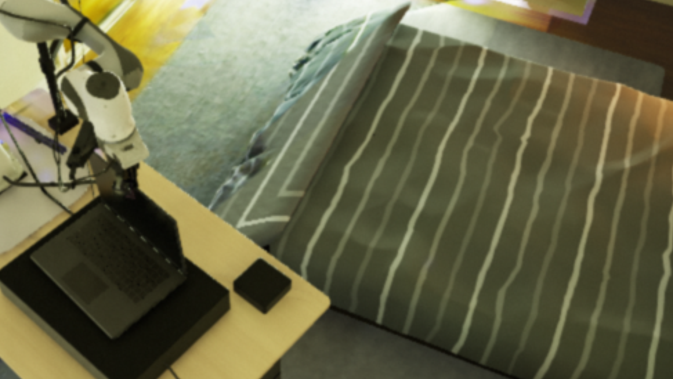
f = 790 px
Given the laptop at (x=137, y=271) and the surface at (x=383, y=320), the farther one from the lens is the surface at (x=383, y=320).
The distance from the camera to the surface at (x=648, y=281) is 9.4 feet.
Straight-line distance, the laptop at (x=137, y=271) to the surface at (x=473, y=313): 4.1 feet.
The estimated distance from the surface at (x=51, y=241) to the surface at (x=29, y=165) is 1.0 feet.
